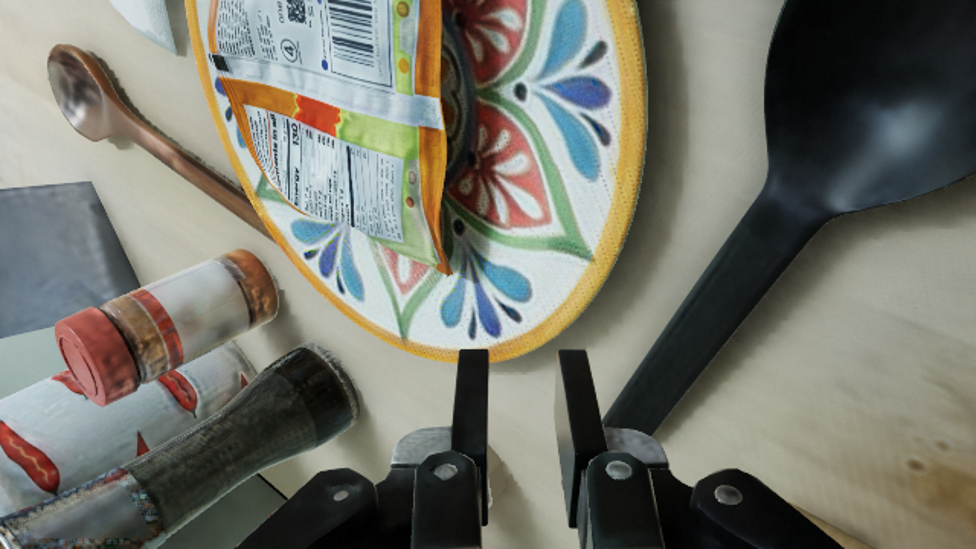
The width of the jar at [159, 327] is 0.052 m.
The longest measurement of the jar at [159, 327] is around 0.093 m.
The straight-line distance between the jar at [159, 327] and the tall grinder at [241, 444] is 0.082 m.
